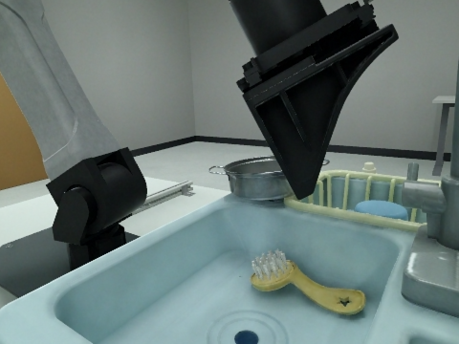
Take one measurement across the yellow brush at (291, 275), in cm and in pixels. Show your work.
Physical size ≈ 9.5 cm
Endpoints: (251, 264), (365, 297)
Apparent size = √((365 − 251)² + (297 − 264)²) = 119 px
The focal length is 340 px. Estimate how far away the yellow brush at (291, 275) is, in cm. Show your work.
Distance = focal length × physical size ÷ apparent size = 340 × 9.5 ÷ 119 = 27.1 cm
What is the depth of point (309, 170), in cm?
24.0
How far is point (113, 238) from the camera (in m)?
0.363
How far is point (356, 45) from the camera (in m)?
0.206
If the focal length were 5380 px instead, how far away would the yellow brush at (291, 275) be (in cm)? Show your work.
Distance = focal length × physical size ÷ apparent size = 5380 × 9.5 ÷ 119 = 429.5 cm
